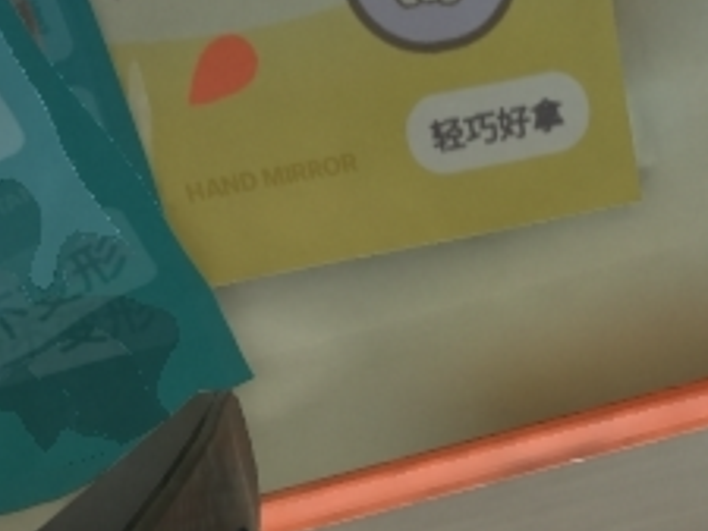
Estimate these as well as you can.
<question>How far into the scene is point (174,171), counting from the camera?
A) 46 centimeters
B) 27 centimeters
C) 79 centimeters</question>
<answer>B</answer>
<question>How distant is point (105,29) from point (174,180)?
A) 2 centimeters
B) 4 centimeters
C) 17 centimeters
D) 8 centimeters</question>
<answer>B</answer>
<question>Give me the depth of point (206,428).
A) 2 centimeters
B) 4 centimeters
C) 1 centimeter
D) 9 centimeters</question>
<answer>D</answer>
